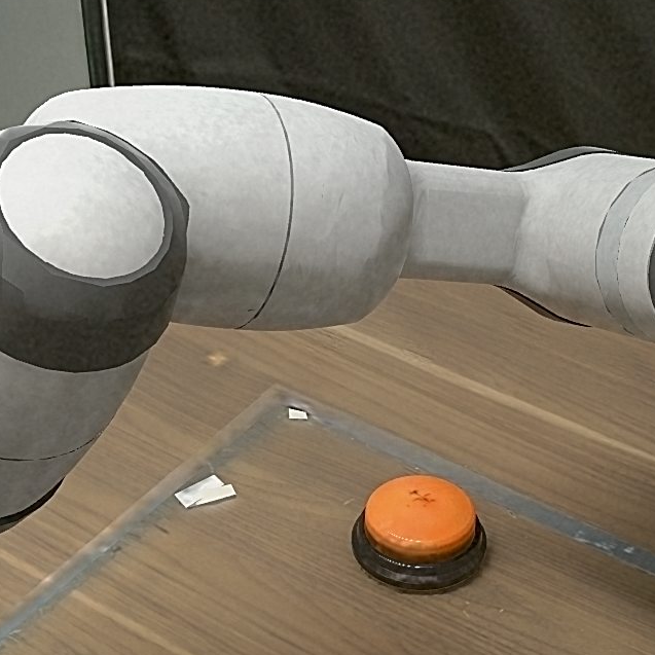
what is distance of the orange button located at column 398, row 552 to the camera
No need to be exact. Answer: 1.3 meters.
Depth comparison between the spot at column 520, row 329 and the spot at column 342, row 639: which is farther? Answer: The spot at column 520, row 329.
Please give distance of the spot at column 520, row 329 from the orange button located at column 398, row 552. No need to be exact. Answer: 0.3 meters.
Does the spot at column 362, row 440 lie beyond 3.1 meters of the camera? Answer: No.
i need the depth for the spot at column 310, row 269
No need to be exact. Answer: 0.9 meters.
How distant is the spot at column 654, row 13 from the spot at column 408, row 289? No need to be exact. Answer: 0.3 meters.
